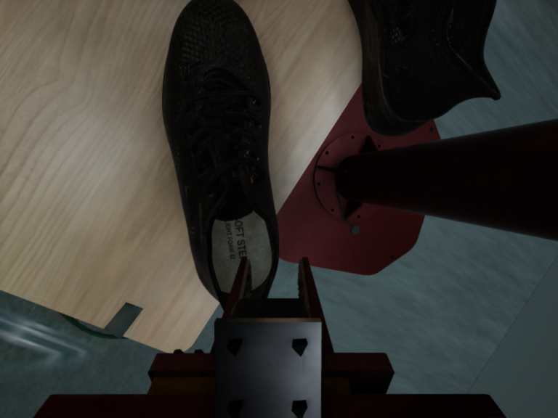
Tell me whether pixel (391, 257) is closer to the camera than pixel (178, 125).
No
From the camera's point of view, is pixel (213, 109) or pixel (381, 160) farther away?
Pixel (381, 160)
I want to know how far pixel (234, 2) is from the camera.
Approx. 17.6 centimetres
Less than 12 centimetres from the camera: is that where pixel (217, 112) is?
No
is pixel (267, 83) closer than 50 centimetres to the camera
Yes
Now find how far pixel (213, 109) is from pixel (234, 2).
Approx. 9.6 centimetres
